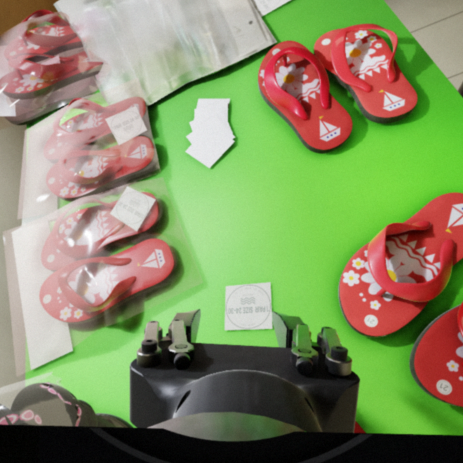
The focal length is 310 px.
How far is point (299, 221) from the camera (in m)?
0.343
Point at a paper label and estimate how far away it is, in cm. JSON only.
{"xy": [257, 302], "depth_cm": 32.1}
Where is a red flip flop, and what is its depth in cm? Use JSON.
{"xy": [460, 356], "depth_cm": 24.7}
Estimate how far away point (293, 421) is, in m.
0.076
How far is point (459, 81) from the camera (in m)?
1.185
